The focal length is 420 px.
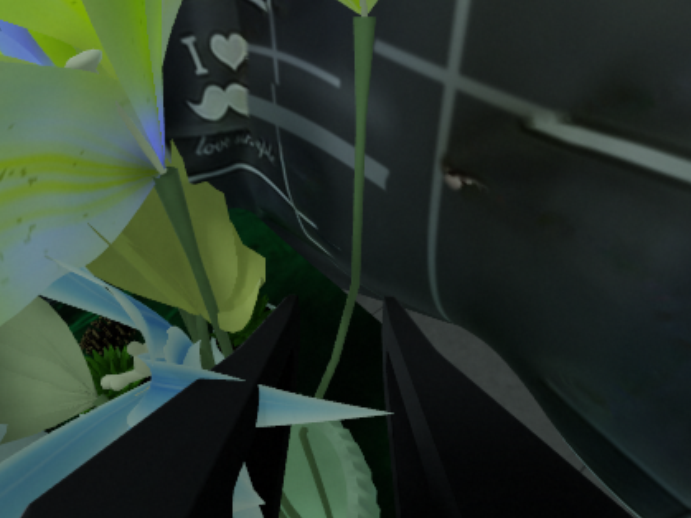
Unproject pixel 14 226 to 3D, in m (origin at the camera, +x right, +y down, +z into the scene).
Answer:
(-0.052, -0.005, 0.065)

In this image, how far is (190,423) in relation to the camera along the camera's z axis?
0.206ft

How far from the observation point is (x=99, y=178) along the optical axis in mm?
80

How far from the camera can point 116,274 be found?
11.4cm

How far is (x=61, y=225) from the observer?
0.076m

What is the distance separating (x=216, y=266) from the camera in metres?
0.107

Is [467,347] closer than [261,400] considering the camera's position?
No

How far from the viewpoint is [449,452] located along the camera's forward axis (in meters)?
0.057

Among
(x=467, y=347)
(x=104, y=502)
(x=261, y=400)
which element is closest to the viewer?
(x=104, y=502)

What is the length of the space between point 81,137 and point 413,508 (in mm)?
99

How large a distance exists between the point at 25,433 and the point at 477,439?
110mm

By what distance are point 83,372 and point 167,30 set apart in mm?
83

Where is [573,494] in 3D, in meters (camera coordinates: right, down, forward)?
(0.027, 0.027, 0.051)

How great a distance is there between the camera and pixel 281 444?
10.0cm

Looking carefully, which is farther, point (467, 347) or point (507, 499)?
point (467, 347)

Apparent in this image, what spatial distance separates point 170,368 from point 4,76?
0.164 ft

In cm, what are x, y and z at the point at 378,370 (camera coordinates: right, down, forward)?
(2.6, 8.6, 33.7)

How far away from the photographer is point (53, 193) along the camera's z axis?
0.239 ft

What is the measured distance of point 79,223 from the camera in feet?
0.259

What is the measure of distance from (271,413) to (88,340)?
0.335 m

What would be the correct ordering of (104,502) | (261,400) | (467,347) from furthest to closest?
(467,347) > (261,400) > (104,502)
